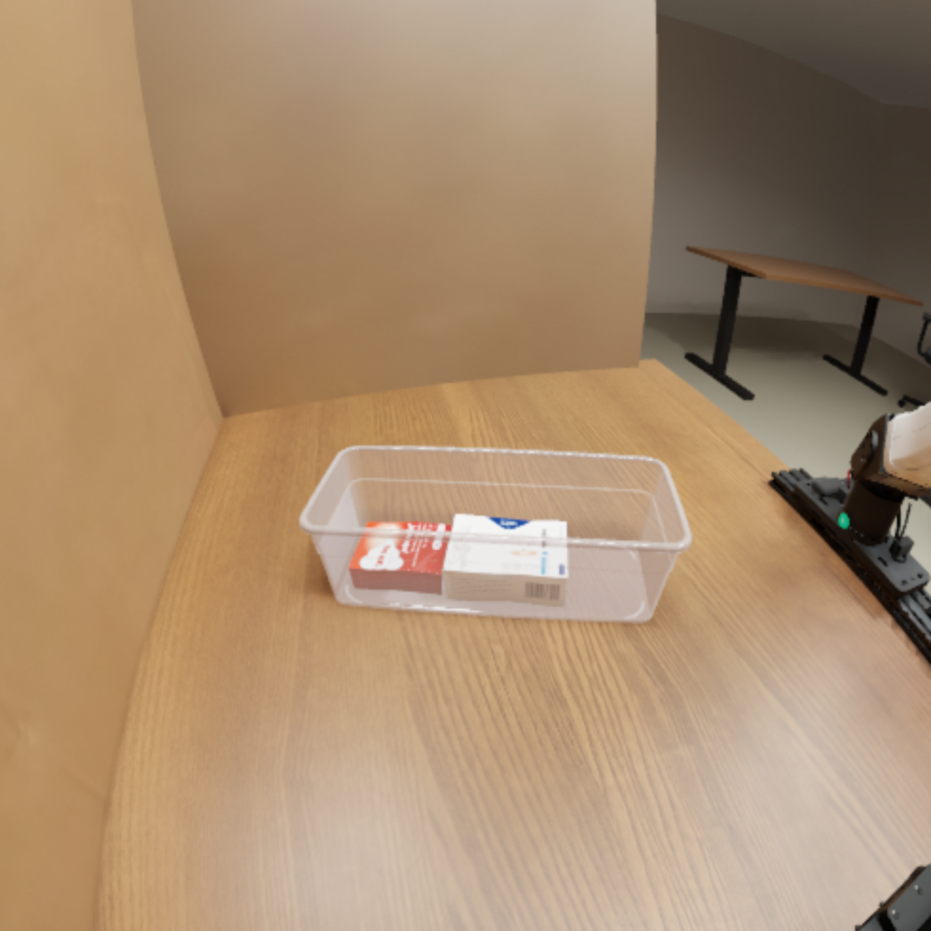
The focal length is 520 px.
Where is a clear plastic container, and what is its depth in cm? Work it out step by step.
Pixel: (590, 565)
Edges: (299, 522), (689, 542)
Apparent span = sqrt((689 - 299)^2 + (542 - 522)^2) = 391 px
True span: about 32.3 cm
Depth = focal length * true span / apparent span = 520 * 32.3 / 391 = 43.0 cm
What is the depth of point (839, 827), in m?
0.261
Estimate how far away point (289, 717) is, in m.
0.365
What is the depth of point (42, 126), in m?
0.258
